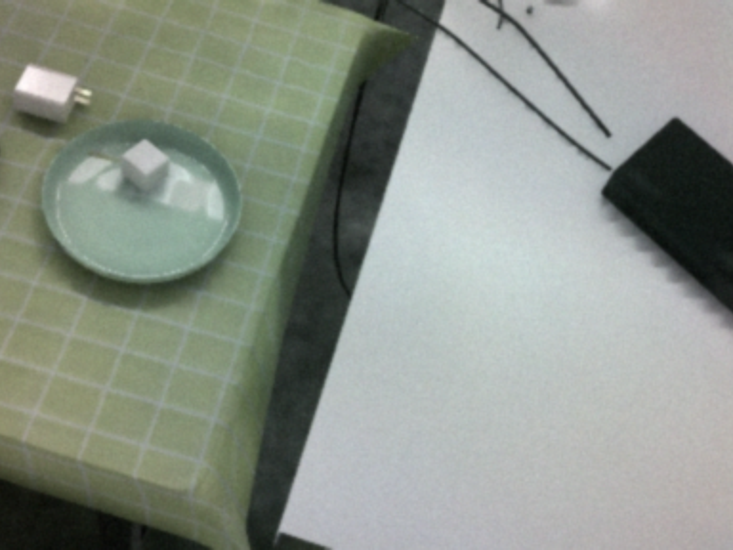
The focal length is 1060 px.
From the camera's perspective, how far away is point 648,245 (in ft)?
3.239

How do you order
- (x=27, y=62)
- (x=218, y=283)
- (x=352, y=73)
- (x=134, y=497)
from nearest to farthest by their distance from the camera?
1. (x=134, y=497)
2. (x=218, y=283)
3. (x=27, y=62)
4. (x=352, y=73)

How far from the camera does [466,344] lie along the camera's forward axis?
89.0 cm

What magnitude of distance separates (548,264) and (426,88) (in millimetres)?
219

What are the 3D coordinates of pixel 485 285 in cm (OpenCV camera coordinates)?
(10.4, 0.9, 92.7)

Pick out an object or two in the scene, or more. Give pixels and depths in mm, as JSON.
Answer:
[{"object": "pale green plate", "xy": [125, 222], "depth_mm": 992}, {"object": "white cube", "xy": [140, 165], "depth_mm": 995}, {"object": "flat black box", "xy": [665, 193], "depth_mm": 982}]

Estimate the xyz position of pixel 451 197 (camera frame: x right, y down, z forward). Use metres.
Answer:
(0.077, -0.070, 0.972)

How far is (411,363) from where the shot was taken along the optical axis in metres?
0.870

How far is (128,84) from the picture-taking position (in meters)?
1.086

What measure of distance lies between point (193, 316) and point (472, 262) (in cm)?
25.5

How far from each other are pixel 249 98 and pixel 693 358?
20.19 inches

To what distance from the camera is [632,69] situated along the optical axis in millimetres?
1111

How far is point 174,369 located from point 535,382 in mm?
310

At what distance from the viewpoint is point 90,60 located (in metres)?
1.092

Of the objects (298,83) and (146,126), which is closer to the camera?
(146,126)

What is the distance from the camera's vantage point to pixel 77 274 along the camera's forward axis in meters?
0.957

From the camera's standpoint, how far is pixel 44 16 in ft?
3.650

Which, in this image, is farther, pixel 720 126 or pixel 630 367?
pixel 720 126
